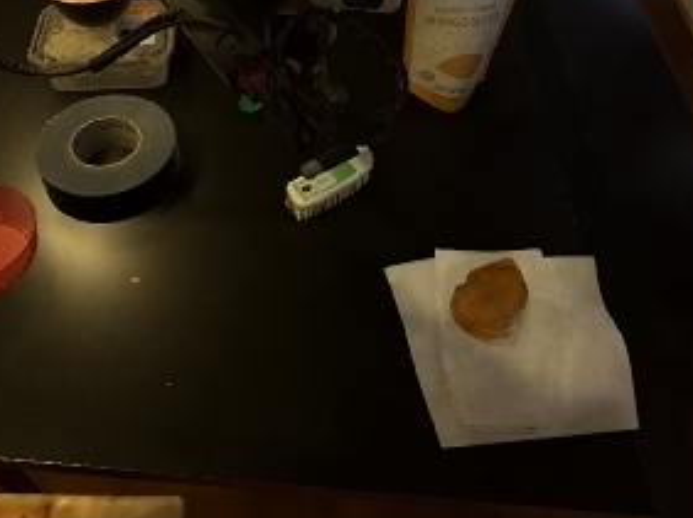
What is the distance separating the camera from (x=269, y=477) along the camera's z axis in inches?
22.47

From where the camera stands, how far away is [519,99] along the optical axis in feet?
2.79

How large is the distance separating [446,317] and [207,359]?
231 millimetres

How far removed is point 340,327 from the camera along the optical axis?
2.127ft

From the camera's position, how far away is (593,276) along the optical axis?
0.69m

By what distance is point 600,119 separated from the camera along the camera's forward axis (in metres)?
1.27

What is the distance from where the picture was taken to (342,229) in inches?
27.98

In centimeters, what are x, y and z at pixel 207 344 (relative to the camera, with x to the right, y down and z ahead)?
(-13.3, 7.7, 62.5)

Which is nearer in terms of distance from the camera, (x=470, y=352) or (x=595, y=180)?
(x=470, y=352)

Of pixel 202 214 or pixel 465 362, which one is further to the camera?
pixel 202 214

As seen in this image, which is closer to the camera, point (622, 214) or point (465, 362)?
point (465, 362)

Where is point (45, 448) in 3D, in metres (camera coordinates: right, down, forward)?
(-0.255, 0.155, 0.563)

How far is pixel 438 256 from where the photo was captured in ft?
2.27

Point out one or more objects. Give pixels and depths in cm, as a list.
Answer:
- grey tape roll (77,177): 65.4 cm
- napkins (578,357): 64.9 cm

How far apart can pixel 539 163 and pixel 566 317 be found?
0.21 m

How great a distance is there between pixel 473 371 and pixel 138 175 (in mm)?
384

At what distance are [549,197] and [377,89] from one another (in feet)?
0.84

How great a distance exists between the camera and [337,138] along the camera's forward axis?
0.41m
